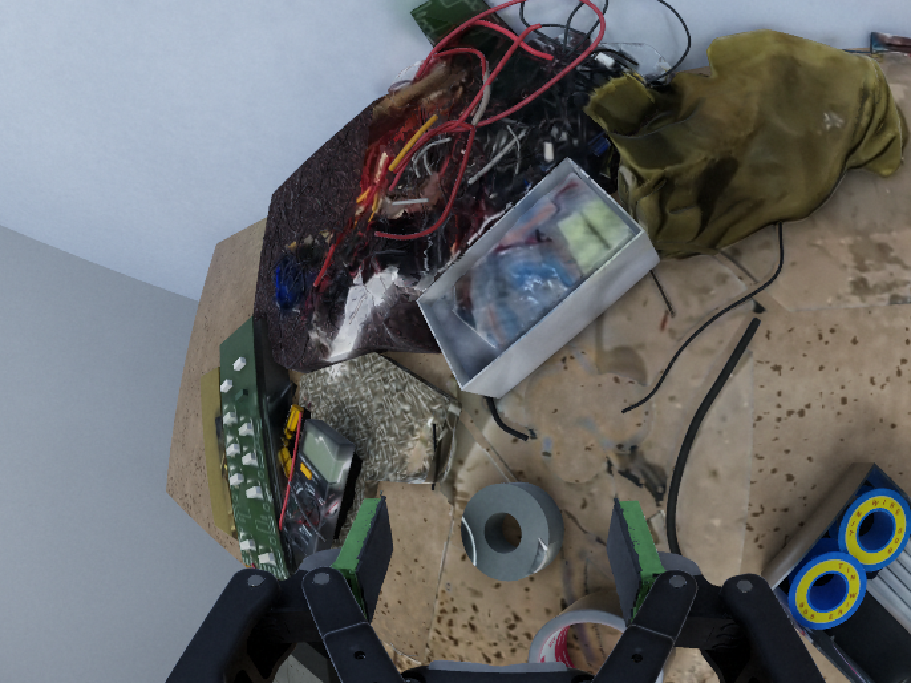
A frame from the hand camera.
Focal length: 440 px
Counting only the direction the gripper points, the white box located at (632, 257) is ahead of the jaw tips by eighteen centimetres.
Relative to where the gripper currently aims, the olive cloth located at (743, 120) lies eighteen centimetres right and eighteen centimetres up.
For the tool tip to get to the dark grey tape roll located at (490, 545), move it one centimetre left, fifteen centimetres down and fourteen centimetres forward.
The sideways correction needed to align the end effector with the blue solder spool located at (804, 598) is eighteen centimetres right.
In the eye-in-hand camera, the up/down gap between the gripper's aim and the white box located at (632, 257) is eight centimetres up.
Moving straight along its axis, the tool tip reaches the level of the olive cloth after sixteen centimetres.
